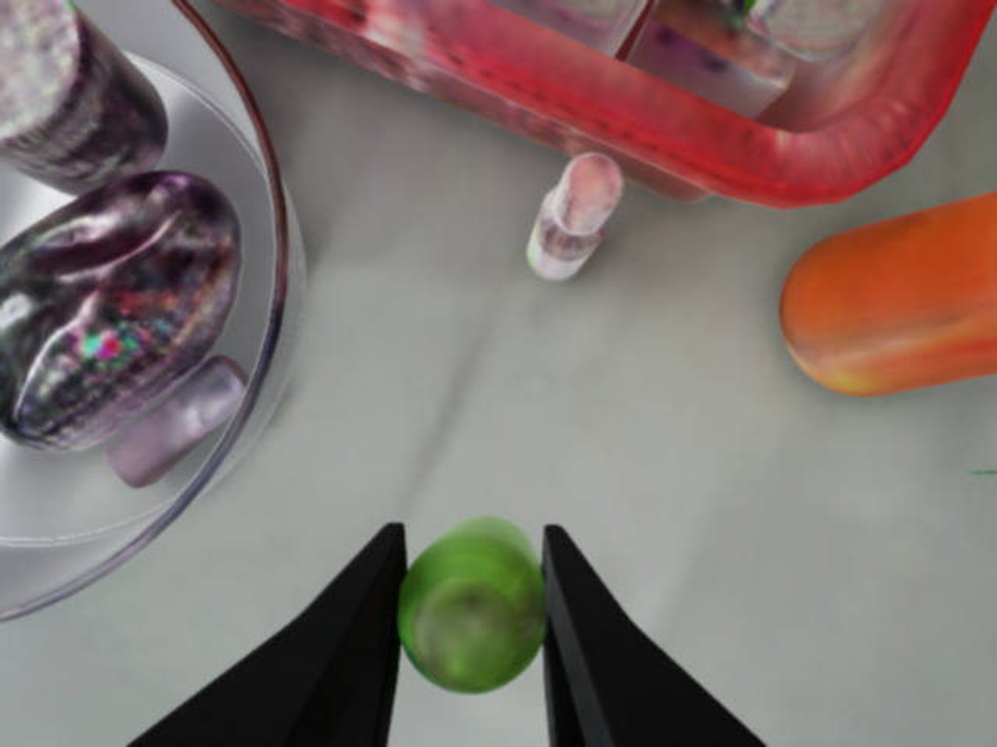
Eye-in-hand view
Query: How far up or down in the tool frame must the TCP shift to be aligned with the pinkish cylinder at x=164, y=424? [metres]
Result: It's 0.027 m down in the gripper's frame.
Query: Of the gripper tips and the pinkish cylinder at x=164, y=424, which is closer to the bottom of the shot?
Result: The gripper tips are nearer the bottom of the shot than the pinkish cylinder at x=164, y=424.
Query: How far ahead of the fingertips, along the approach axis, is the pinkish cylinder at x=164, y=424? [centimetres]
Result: 8.3 cm forward.
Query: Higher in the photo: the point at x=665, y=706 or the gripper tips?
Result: The gripper tips are higher in the photo.
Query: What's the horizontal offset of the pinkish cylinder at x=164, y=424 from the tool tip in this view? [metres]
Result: Around 0.103 m to the left.
